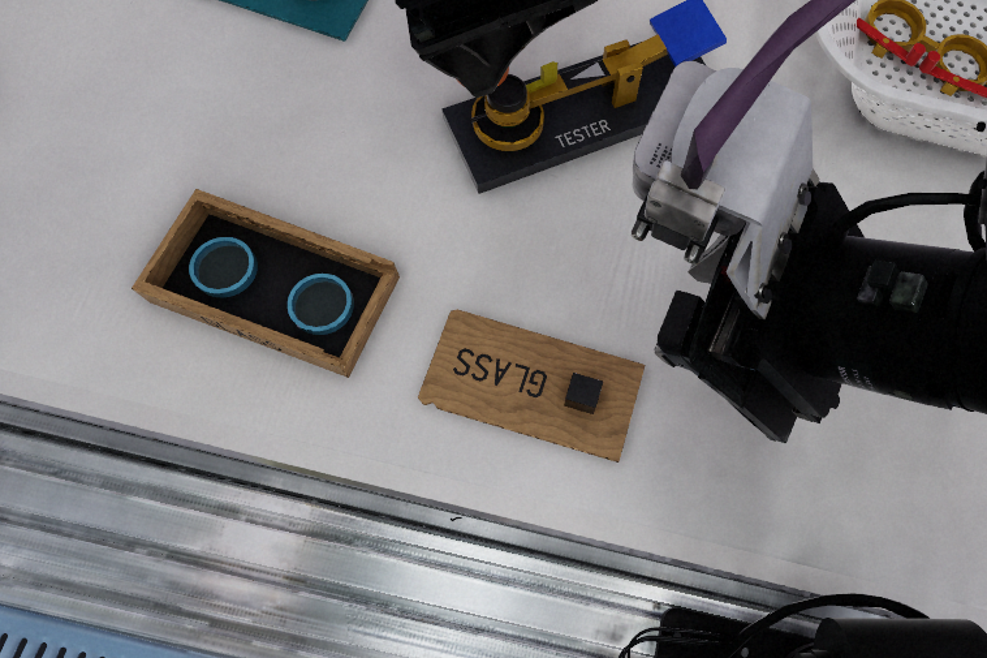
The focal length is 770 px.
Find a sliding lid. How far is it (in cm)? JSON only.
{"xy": [538, 386], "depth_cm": 49.8}
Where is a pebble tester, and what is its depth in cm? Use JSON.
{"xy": [537, 117], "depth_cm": 54.0}
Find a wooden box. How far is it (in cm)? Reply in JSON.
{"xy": [208, 220], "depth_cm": 51.7}
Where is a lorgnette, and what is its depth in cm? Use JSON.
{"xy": [918, 24], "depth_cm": 62.7}
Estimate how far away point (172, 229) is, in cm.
49.0
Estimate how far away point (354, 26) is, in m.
0.589
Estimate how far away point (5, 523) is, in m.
0.444
